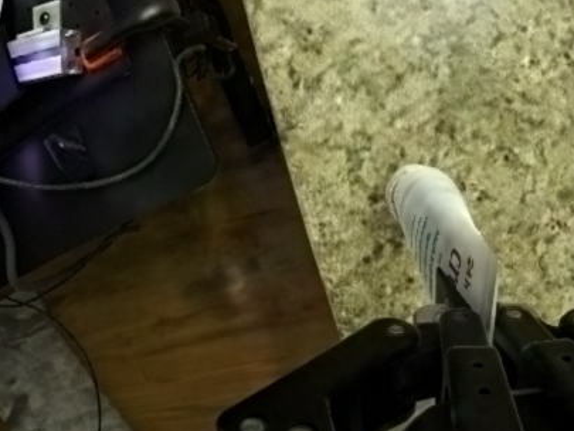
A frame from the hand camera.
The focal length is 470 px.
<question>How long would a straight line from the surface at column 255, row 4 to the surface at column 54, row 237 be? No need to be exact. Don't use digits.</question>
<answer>Thirty-six centimetres.</answer>
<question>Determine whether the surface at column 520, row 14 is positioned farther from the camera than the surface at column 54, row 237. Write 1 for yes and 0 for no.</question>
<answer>0</answer>
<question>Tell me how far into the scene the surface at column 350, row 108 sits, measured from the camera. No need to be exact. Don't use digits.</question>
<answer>Thirty-one centimetres.</answer>
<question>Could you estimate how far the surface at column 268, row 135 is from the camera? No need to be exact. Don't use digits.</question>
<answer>One hundred eleven centimetres.</answer>
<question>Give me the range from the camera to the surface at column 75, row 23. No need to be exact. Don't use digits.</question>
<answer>Forty-three centimetres.</answer>
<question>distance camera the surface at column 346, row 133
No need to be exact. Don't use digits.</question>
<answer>Thirty-two centimetres.</answer>
